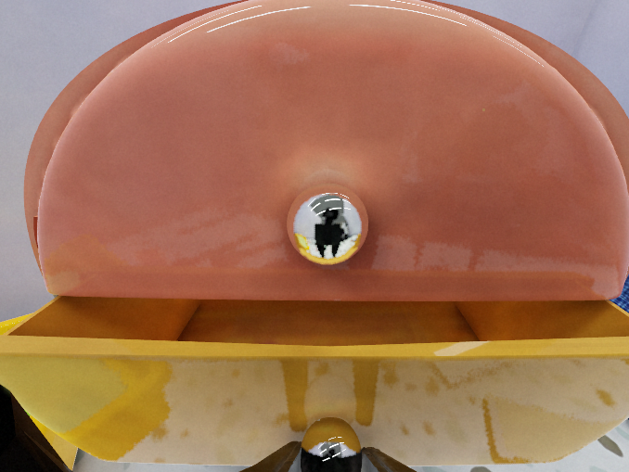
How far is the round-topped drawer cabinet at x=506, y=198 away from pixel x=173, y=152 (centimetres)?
9.1

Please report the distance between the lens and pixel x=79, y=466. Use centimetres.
18.0

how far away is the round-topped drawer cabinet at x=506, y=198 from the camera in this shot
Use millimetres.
63

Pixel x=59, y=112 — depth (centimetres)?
6.7

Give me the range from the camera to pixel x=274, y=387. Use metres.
0.072

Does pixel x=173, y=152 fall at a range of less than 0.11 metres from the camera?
Yes

